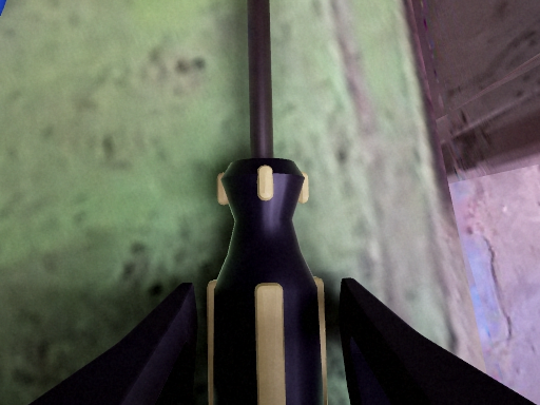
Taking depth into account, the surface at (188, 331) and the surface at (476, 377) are 6.2 centimeters apart.
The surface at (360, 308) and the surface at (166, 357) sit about 3.9 centimeters from each other.
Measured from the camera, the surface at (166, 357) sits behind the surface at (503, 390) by 2.2 centimeters.
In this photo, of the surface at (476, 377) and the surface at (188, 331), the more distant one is the surface at (188, 331).
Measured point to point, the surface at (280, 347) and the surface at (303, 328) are 0.7 centimeters apart.
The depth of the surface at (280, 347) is 9.5 centimeters.
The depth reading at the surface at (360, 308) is 9.2 centimeters.
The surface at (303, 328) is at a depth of 9.9 centimeters.
